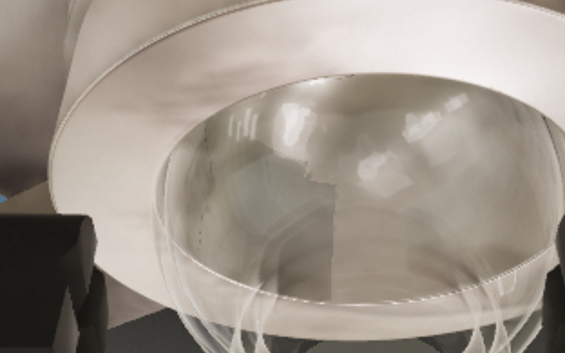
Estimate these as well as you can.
Q1. For the log: distance between the point at (172, 89) and the point at (87, 163) in meters?
A1. ~0.018 m

Q2. Am I right that the point at (475, 46) is closer to the camera than the point at (147, 190), or not?
A2. yes

Q3. If I'm looking through this camera, how far away is the point at (172, 89) in meters?
A3. ~0.107 m

